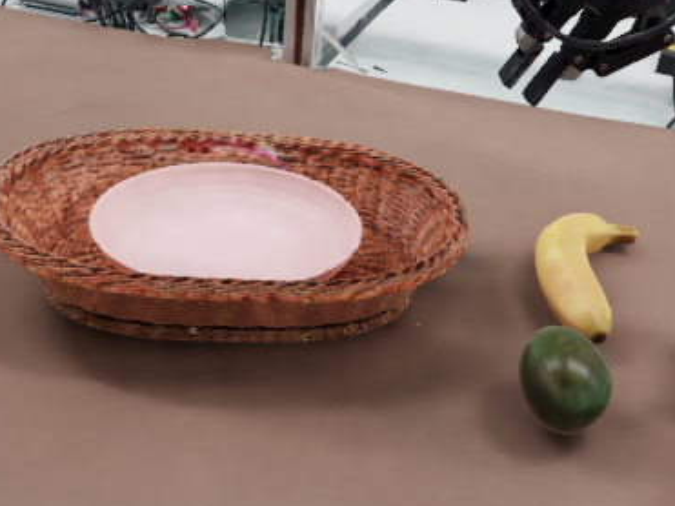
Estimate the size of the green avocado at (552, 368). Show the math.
True size: about 6.7 cm
Opposite edges: (525, 342), (600, 416)
Size in the image = sqrt((600 - 525)^2 + (416 - 342)^2) = 105 px
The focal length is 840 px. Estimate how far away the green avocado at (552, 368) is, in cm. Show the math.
Depth = focal length * true size / size in the image = 840 * 6.7 / 105 = 53.6 cm
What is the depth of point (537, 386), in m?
0.51
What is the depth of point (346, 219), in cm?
67.1
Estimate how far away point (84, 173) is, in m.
0.67
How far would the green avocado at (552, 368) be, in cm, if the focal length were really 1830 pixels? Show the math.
Depth = focal length * true size / size in the image = 1830 * 6.7 / 105 = 116.8 cm
